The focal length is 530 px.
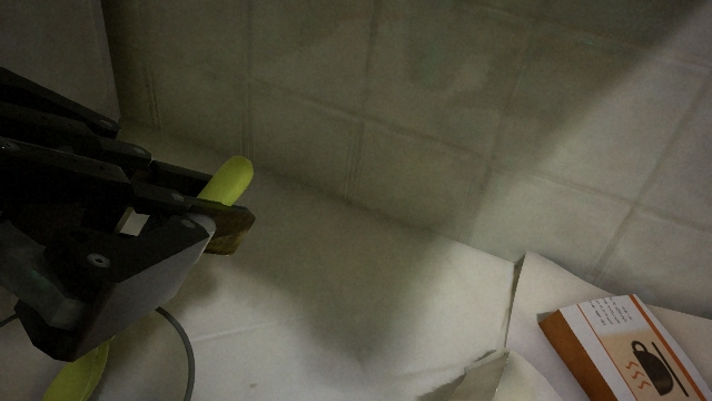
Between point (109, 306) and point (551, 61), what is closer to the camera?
point (109, 306)

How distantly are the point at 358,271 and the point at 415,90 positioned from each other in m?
0.148

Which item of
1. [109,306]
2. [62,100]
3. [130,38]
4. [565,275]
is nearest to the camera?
[109,306]

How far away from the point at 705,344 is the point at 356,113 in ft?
1.036

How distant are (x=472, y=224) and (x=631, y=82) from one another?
0.165m

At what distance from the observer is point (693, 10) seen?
30.5cm

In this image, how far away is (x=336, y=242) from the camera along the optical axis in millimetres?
447

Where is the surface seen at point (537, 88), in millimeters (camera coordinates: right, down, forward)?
(125, -77, 365)

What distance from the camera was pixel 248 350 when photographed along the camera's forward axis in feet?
1.165

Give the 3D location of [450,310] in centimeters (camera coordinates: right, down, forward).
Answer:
(7.2, 8.4, 40.6)

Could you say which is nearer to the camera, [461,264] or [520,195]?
[520,195]

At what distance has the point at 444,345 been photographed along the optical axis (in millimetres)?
379

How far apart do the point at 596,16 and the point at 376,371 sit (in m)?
0.266

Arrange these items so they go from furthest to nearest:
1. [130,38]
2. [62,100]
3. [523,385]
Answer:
[130,38], [523,385], [62,100]

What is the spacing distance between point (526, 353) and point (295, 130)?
262 mm

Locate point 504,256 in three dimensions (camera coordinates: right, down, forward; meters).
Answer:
(0.127, 0.048, 0.455)

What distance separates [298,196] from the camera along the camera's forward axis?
48.7 centimetres

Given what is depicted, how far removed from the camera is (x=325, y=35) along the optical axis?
1.338ft

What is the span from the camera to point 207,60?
18.41 inches

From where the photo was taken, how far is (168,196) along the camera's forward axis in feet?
0.623

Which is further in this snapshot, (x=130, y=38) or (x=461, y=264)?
(x=130, y=38)

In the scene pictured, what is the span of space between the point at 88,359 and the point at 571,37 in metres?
0.330

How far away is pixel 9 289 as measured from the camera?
132mm
